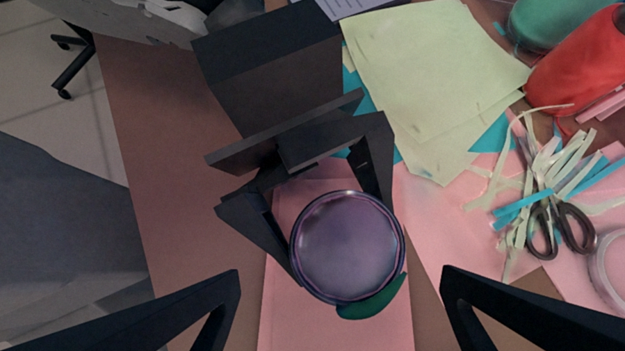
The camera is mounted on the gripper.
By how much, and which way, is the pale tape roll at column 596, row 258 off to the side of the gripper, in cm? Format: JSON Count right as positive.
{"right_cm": 24.6}

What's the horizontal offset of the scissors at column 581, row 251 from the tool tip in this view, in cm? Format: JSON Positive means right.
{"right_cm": 23.7}

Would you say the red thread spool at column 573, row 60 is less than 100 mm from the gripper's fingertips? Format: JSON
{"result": false}

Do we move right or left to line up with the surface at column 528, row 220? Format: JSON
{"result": "right"}

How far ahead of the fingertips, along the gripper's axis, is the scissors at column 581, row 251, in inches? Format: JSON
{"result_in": 4.5}

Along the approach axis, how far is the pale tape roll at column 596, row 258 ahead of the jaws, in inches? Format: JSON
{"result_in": 4.2}

